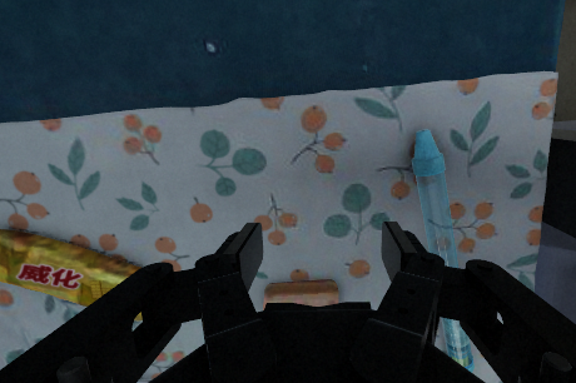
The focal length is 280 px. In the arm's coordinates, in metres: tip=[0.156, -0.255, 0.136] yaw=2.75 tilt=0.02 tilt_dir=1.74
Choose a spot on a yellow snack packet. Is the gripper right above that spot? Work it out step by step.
Yellow snack packet: at (84, 268)
Where the gripper would land: (323, 171)
Offset right in the image ~ -0.266 m
Offset up in the image ~ -0.102 m
Image right, in the arm's axes = (cos(yaw), sin(yaw)) = (cos(2.75), sin(2.75)) = (-0.924, 0.382)
Image up, in the arm's axes = (-sin(yaw), cos(yaw)) = (-0.382, -0.924)
Move = offset right * image right + offset up * image up = -0.266 * (-0.924, 0.382) + (-0.102) * (-0.382, -0.924) = (0.285, -0.007) m
Target = tip + move = (0.156, -0.255) + (0.285, -0.007) = (0.441, -0.262) m
Length of the move = sqrt(0.285**2 + (-0.007)**2) = 0.285 m
Lined up (within 0.02 m)? 0.285 >= 0.02, so no
